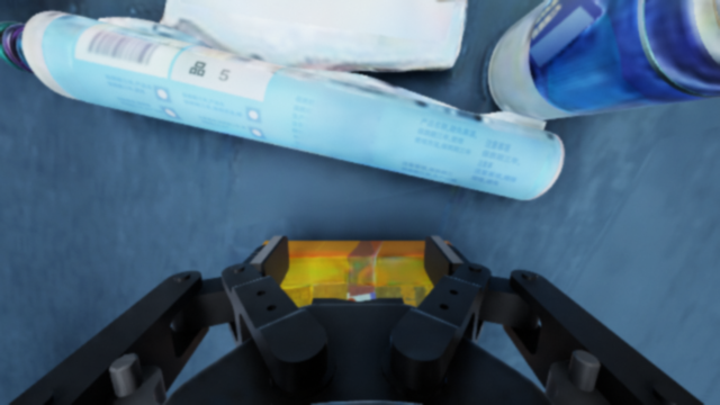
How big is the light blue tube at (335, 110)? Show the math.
Real span ≈ 29.5 cm
Edge pixels: (22, 40), (563, 161)
Apparent span = √((563 − 22)² + (161 − 40)²) = 554 px
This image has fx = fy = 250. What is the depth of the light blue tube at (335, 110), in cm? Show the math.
Distance from the camera = focal length × real span / apparent span = 250 × 29.5 / 554 = 13.3 cm
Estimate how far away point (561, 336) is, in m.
0.070
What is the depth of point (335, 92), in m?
0.136
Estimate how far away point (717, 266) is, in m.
0.213
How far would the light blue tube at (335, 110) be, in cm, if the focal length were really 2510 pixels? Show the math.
Distance from the camera = focal length × real span / apparent span = 2510 × 29.5 / 554 = 133.7 cm
